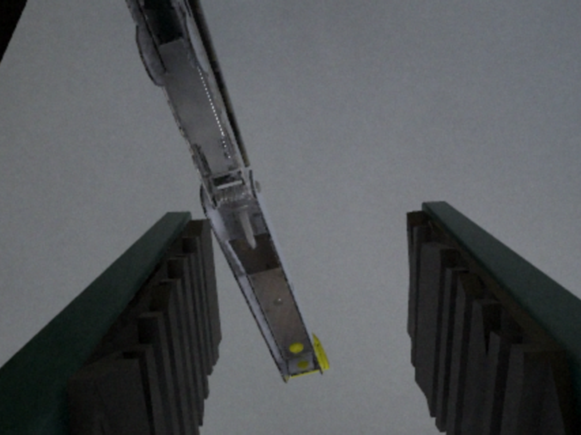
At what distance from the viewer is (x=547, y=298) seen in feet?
0.144

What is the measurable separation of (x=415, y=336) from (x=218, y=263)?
0.885 feet

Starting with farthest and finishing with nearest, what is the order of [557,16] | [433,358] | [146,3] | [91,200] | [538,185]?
1. [91,200]
2. [538,185]
3. [557,16]
4. [146,3]
5. [433,358]

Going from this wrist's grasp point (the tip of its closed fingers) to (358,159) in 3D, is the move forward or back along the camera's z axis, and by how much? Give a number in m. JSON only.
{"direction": "forward", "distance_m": 0.222}

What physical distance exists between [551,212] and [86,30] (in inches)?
12.70

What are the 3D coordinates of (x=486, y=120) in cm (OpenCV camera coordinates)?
(12.5, -6.2, 28.9)

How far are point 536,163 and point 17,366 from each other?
318 millimetres

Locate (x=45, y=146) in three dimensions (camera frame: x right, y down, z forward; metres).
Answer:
(-0.163, -0.048, 0.316)

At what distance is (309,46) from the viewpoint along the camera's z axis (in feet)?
0.938

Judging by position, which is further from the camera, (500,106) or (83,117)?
(83,117)

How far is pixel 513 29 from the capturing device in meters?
0.274

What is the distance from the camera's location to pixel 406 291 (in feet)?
1.065

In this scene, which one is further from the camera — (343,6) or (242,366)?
(242,366)

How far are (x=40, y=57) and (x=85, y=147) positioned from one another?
61 millimetres

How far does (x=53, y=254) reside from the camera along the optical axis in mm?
337

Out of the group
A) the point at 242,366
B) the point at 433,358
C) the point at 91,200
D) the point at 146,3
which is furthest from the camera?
the point at 242,366

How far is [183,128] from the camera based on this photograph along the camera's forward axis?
112 mm

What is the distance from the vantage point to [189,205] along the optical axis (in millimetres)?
320

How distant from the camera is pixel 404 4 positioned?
0.275 m

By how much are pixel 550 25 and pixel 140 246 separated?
0.980ft

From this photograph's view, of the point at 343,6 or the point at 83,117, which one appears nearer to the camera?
the point at 343,6

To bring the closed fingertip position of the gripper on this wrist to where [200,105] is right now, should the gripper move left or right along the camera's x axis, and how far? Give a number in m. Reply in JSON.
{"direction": "left", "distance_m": 0.024}

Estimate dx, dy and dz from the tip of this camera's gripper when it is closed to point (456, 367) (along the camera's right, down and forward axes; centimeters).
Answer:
(1.6, 0.7, -2.9)

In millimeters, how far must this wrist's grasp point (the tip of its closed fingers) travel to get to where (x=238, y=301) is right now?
264

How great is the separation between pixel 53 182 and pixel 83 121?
0.160 feet

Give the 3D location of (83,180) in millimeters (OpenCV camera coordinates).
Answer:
(-140, -25, 320)

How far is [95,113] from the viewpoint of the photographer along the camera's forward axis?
1.009 ft
